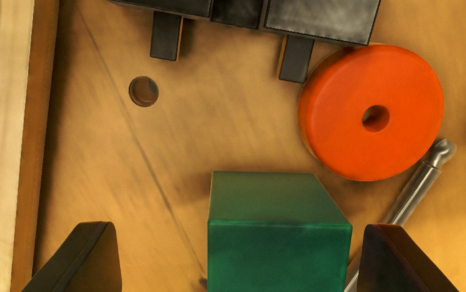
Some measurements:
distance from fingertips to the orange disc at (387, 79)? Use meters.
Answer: 0.06
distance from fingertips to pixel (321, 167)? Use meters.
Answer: 0.04
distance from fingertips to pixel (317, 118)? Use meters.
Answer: 0.04
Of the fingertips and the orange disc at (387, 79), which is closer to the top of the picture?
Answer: the orange disc at (387, 79)
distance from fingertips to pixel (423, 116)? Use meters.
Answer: 0.06
